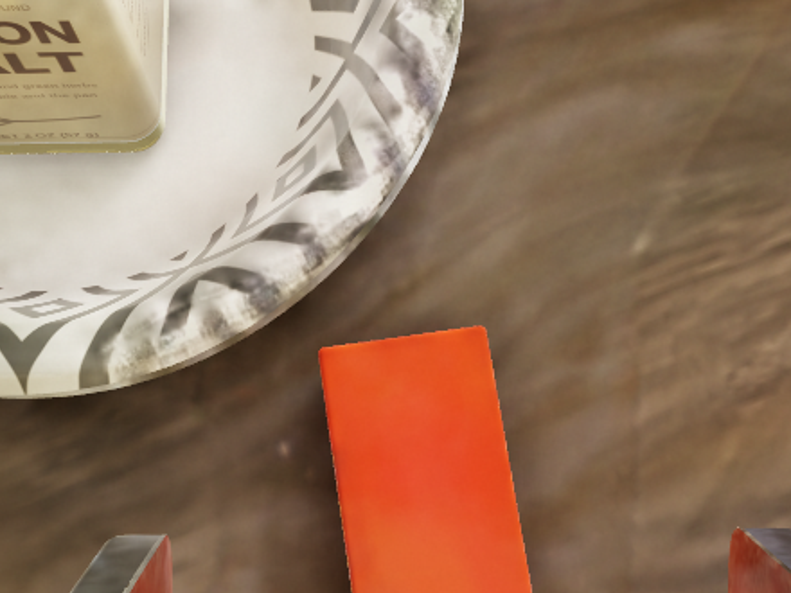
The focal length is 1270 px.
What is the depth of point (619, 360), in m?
0.242
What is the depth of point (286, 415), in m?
0.239
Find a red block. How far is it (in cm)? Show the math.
Position in the image: (441, 428)
Edge pixels: (339, 510), (513, 485)
Apparent size = √((513 - 339)² + (510 - 485)²) = 176 px
True size ≈ 2.9 cm
Depth = focal length · true size / apparent size = 1270 · 2.9 / 176 = 20.9 cm
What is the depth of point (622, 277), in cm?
24.6
